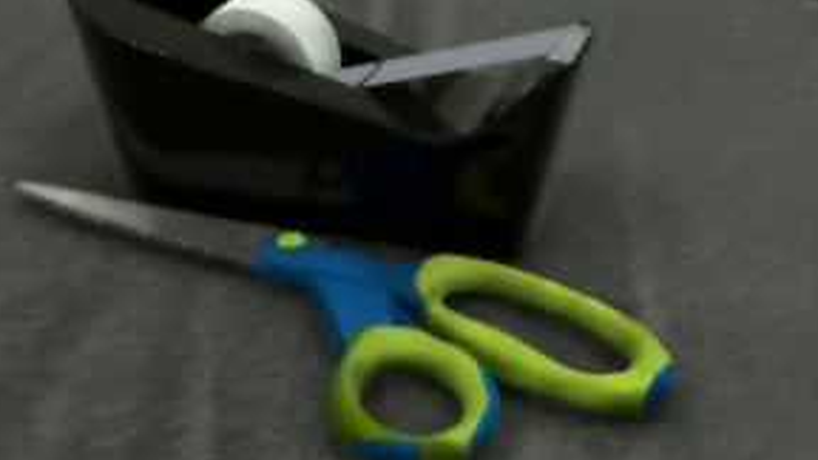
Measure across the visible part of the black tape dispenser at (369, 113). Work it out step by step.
Real size: about 14.2 cm
Edge pixels: (85, 66), (561, 146)
Apparent size = sqrt((561 - 85)^2 + (146 - 66)^2) = 483 px
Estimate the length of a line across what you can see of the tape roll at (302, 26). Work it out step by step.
Real size: about 3.6 cm
Edge pixels: (221, 6), (337, 42)
Apparent size = sqrt((337 - 221)^2 + (42 - 6)^2) = 121 px
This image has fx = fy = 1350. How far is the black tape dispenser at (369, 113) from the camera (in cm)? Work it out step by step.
Distance = focal length * real size / apparent size = 1350 * 14.2 / 483 = 39.7 cm
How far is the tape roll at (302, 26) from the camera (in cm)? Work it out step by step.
Distance = focal length * real size / apparent size = 1350 * 3.6 / 121 = 40.2 cm
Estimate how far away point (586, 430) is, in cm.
33.7
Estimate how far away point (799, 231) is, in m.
0.420
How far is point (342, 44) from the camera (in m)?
0.412
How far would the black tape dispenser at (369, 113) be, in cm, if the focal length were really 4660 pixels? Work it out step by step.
Distance = focal length * real size / apparent size = 4660 * 14.2 / 483 = 137.0 cm
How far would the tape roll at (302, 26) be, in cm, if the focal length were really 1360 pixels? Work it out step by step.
Distance = focal length * real size / apparent size = 1360 * 3.6 / 121 = 40.5 cm
